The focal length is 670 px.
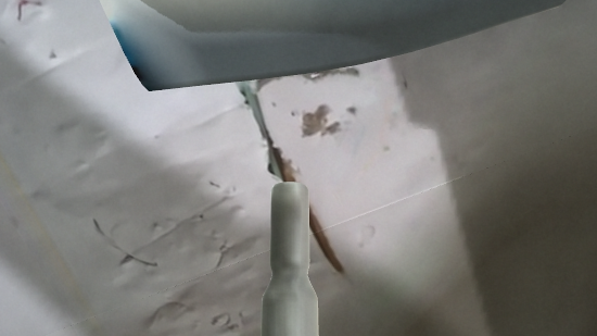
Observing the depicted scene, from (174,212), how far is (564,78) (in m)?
0.15

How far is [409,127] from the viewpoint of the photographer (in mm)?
234

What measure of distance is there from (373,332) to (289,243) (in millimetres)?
174

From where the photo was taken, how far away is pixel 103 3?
0.317 ft

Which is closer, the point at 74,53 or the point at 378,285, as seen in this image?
the point at 74,53

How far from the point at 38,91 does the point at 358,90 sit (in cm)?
11.3

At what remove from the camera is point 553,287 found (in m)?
0.25

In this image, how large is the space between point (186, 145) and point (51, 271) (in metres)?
0.08

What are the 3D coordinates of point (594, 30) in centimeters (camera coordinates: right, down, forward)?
(9.7, -4.5, 21.9)

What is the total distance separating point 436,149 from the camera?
0.24 meters

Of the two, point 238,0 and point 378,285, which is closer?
point 238,0

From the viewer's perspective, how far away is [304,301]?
9.8 cm

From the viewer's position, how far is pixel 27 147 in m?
0.24

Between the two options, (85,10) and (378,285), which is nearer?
(85,10)

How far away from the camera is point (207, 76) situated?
0.345 ft

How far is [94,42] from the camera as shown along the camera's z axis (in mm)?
230

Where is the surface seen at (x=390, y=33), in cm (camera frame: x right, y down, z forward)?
(1.4, -2.0, 10.0)
